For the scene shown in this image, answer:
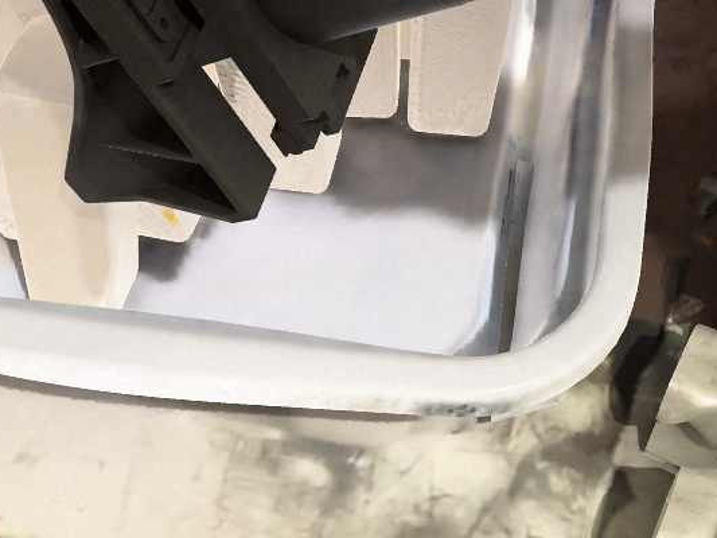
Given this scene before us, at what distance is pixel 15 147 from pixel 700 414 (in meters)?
0.250

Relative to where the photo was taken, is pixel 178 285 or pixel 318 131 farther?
pixel 178 285

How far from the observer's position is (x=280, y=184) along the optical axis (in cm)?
53.3

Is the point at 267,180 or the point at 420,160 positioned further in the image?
the point at 420,160

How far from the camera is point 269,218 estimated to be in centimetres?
53.2

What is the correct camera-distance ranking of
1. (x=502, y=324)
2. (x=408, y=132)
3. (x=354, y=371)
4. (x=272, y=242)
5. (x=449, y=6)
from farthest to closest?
1. (x=408, y=132)
2. (x=272, y=242)
3. (x=502, y=324)
4. (x=354, y=371)
5. (x=449, y=6)

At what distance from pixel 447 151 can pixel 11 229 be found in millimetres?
188

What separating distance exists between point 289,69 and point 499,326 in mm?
192

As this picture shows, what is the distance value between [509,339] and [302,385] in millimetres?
118

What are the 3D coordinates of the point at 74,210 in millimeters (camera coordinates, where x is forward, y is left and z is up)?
(437, 99, 20)

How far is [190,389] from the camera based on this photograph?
1.302ft

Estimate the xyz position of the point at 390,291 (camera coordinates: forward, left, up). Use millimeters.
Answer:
(509, -13, -9)

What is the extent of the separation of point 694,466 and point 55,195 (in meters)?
0.246

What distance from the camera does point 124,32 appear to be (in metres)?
0.311

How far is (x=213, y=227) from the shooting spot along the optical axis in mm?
529

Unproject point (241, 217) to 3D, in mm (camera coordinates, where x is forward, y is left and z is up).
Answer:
(356, 33, 15)

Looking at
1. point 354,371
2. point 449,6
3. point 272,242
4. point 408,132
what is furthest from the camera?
point 408,132

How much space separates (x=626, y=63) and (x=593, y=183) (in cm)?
4.8

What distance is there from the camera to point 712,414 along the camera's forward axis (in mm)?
439

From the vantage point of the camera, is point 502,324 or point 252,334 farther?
point 502,324

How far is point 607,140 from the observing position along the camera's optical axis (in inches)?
17.65

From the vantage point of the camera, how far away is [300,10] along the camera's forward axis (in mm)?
325

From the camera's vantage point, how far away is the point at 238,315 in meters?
0.503
